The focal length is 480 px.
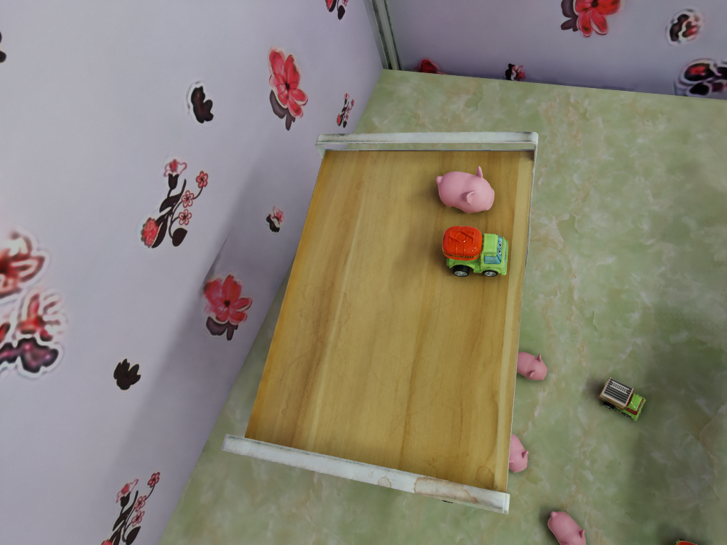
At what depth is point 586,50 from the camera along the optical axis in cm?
81.7

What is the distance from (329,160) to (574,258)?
0.432 metres

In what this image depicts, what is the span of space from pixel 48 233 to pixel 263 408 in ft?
0.868

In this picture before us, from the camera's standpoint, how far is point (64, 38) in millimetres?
417

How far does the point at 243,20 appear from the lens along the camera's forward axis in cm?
60.2

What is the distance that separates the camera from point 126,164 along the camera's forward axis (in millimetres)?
501

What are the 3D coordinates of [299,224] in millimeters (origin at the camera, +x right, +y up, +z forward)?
(-111, 83, 835)

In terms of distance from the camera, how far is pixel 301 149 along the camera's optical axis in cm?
78.5

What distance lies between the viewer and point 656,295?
66.4 centimetres

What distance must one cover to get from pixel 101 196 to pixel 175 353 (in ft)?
0.774

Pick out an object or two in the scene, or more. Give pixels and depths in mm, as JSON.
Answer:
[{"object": "pink plastic toy pig", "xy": [471, 201], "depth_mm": 394}, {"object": "wooden shelf", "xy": [369, 279], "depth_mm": 408}, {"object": "toy truck", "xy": [481, 259], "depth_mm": 366}]

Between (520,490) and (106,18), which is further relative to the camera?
(520,490)

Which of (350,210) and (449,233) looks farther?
(350,210)

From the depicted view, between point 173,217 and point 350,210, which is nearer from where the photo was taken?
point 350,210

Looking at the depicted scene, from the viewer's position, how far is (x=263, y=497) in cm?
68.2

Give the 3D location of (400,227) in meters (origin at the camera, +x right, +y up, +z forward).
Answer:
(0.032, 0.040, 0.423)

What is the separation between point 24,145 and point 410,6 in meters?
0.701

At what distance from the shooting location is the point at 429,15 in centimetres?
87.0
